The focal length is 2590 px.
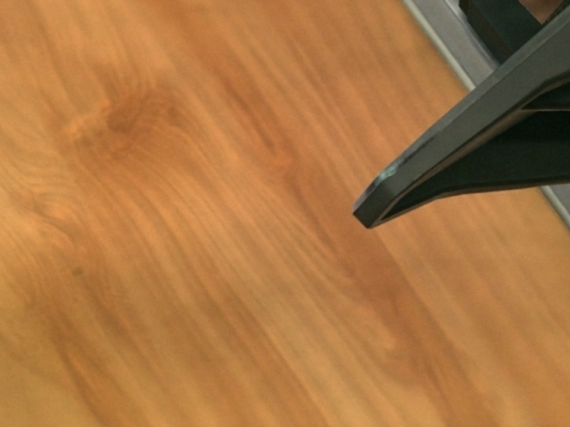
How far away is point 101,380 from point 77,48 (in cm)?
16.6

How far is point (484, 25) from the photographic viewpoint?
88.9 centimetres

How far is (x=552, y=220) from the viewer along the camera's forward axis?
82.0 cm

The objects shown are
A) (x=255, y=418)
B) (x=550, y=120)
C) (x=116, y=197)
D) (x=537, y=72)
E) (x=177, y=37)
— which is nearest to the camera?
(x=537, y=72)

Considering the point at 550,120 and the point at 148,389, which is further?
the point at 148,389

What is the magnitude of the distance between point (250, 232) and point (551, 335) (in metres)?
0.101

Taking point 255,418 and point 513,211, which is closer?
point 255,418

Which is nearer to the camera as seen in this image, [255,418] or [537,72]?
[537,72]

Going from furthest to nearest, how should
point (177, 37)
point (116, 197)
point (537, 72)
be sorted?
point (177, 37), point (116, 197), point (537, 72)

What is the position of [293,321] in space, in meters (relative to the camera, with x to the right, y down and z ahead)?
(0.002, 0.032, 0.778)

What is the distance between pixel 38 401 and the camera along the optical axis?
74.7 cm

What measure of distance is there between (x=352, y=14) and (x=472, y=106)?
420mm

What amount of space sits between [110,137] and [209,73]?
0.048 meters

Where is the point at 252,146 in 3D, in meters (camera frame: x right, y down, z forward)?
(-0.011, -0.022, 0.844)

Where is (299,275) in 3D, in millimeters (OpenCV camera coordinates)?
(4, 19, 795)

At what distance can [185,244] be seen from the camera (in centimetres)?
80.4

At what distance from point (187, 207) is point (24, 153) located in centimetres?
5.9

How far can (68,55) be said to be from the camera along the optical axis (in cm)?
87.9

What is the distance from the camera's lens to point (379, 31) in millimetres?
897

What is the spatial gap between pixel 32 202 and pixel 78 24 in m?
0.098

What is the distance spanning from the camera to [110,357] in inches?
30.03

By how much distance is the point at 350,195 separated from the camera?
82.6 centimetres

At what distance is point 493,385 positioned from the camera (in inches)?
29.92
